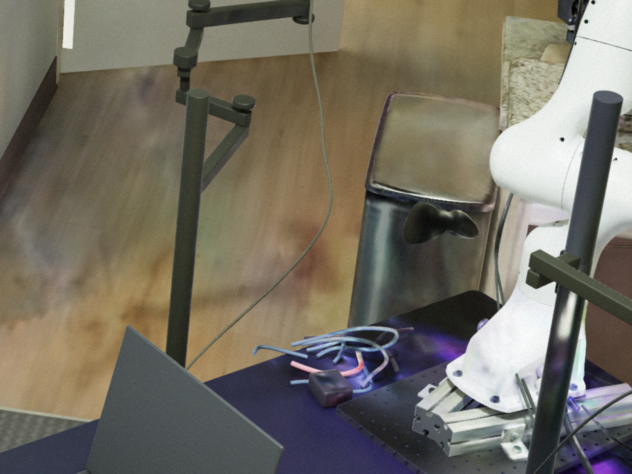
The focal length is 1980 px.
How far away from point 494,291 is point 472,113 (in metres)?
0.647

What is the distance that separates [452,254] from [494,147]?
993 millimetres

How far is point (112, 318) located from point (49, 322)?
0.482ft

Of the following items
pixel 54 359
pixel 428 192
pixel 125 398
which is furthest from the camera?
pixel 54 359

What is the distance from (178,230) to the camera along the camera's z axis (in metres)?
2.852

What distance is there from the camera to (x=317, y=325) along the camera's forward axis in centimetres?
464.9

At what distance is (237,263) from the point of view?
486.2 centimetres

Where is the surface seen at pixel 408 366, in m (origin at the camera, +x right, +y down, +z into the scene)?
(0.147, 0.207, 3.163)

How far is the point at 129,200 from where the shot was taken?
16.658 ft

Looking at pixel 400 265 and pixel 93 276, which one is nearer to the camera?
pixel 400 265

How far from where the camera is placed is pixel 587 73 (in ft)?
9.302

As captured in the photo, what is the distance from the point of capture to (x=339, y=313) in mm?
4708

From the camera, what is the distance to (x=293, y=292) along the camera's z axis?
4767 mm

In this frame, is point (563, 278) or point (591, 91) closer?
point (563, 278)

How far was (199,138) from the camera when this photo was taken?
277.6 centimetres

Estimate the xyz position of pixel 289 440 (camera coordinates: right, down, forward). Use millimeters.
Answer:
(-39, 303, 2949)

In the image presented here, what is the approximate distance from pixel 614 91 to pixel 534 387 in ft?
1.536
